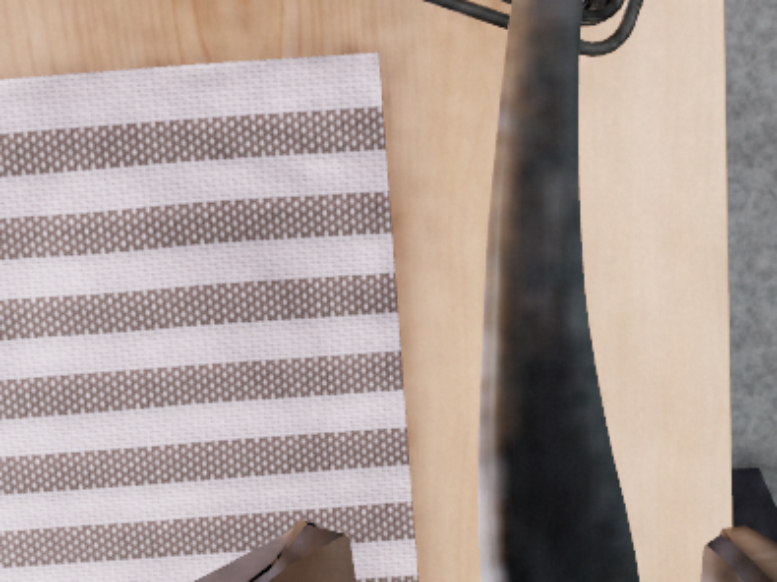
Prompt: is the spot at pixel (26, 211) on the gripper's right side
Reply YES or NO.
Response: NO

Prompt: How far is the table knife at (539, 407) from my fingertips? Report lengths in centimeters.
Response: 2 cm

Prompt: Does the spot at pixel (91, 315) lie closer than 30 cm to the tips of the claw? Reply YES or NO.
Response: YES

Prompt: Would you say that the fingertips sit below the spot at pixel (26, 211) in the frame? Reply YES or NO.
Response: YES

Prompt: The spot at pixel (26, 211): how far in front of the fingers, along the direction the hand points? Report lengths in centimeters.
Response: 18 cm

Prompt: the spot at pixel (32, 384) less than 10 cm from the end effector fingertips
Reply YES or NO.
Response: NO

